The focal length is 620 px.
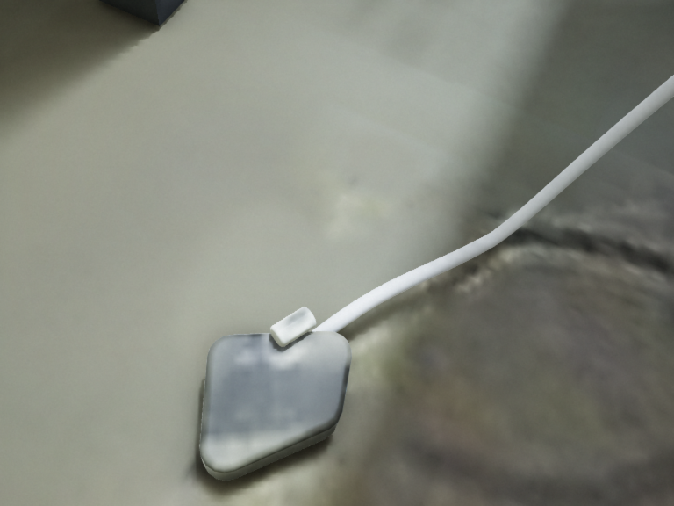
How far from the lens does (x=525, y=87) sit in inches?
18.17

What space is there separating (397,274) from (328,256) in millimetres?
42

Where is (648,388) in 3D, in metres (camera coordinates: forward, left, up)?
(0.351, -0.175, -0.076)

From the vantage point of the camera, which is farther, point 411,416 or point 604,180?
point 604,180

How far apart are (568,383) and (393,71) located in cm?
24.7

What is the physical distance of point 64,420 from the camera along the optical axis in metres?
0.308

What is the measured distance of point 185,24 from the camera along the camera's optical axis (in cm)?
45.6

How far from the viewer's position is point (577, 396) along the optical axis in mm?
344

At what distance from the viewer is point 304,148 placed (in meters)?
0.410

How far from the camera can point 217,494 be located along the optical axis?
0.299 metres

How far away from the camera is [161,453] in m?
0.306

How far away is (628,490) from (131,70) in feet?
1.301

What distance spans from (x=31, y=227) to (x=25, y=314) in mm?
55

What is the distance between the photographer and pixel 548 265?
385 millimetres

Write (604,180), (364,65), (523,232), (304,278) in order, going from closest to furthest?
(304,278), (523,232), (604,180), (364,65)

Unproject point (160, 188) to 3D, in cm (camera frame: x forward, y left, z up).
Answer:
(38.2, 10.8, 4.0)

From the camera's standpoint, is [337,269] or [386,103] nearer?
[337,269]
